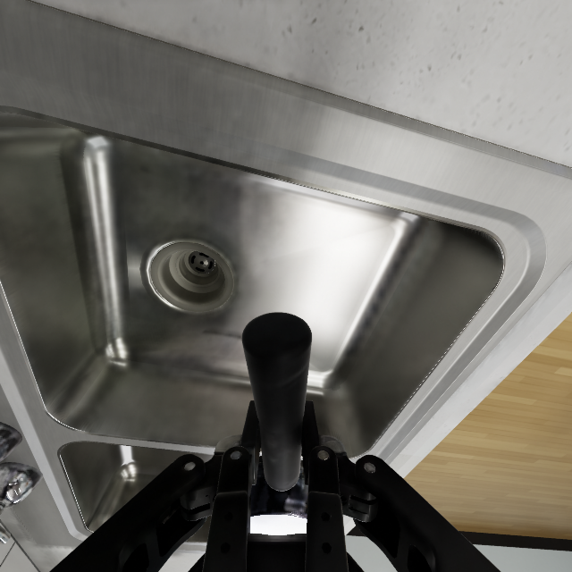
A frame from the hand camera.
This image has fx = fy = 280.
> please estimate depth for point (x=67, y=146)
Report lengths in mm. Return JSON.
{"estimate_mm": 261}
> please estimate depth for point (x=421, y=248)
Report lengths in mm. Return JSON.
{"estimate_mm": 335}
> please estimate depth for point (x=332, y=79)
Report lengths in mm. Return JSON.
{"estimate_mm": 159}
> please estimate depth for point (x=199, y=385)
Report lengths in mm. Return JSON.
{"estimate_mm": 439}
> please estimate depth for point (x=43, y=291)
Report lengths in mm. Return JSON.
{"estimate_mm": 279}
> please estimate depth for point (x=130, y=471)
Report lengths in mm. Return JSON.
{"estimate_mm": 626}
